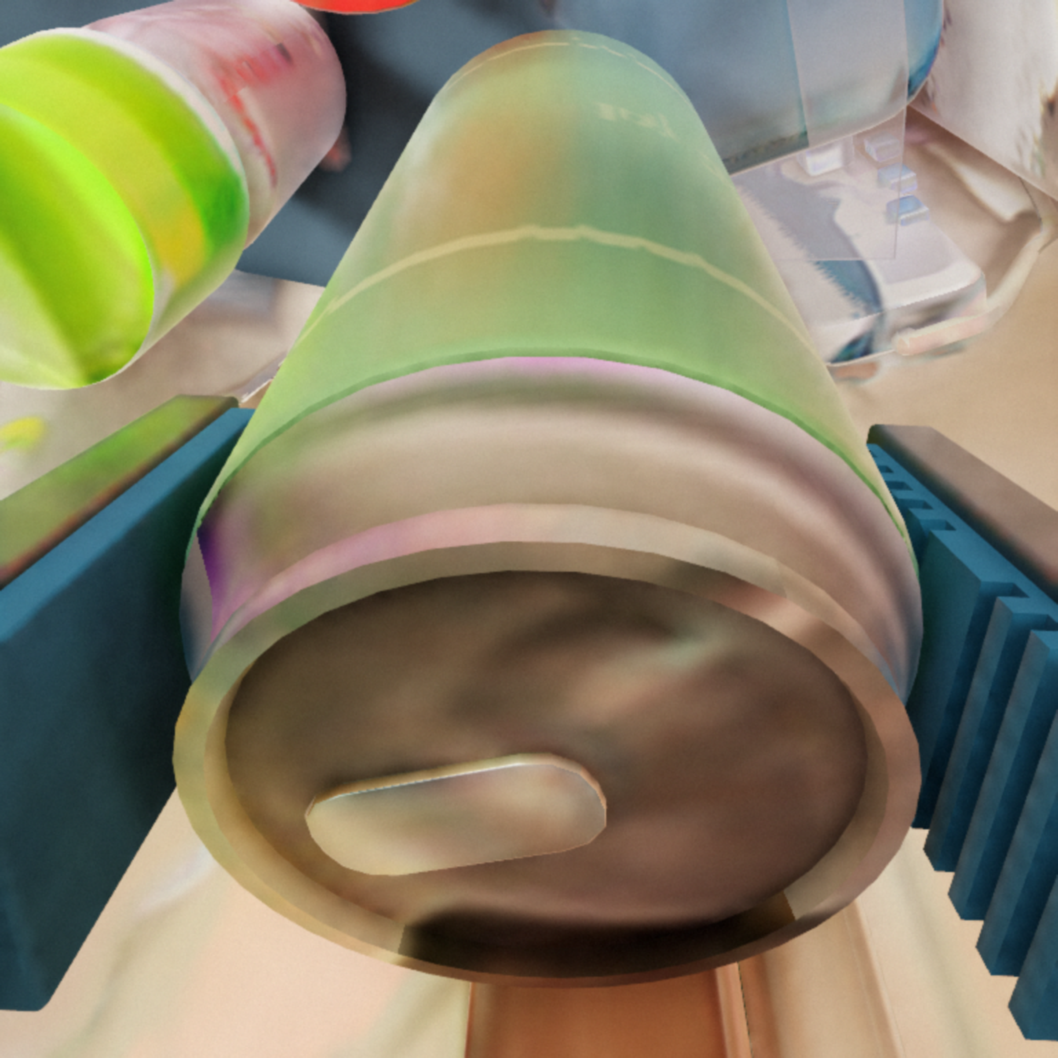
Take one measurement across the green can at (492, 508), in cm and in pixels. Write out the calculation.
Actual span ≈ 4.3 cm
Edges: (201, 506), (900, 512)
Span in the image = sqrt((900 - 201)^2 + (512 - 506)^2) = 699 px
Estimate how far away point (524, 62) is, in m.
0.115
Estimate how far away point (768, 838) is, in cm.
5.7
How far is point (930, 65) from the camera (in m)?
0.190
